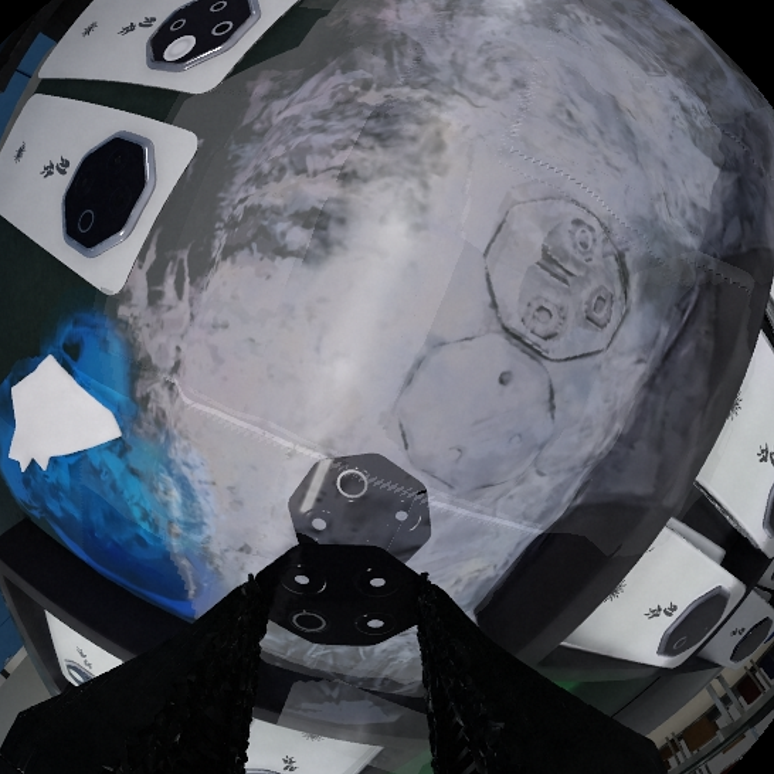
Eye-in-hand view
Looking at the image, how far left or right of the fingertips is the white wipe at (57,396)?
Left: 0.137 meters

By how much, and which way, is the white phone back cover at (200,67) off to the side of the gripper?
Left: 0.061 meters

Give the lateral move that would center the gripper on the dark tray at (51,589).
Left: 0.167 meters

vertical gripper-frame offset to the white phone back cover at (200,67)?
Up: 0.190 meters

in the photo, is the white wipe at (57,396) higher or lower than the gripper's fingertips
Higher

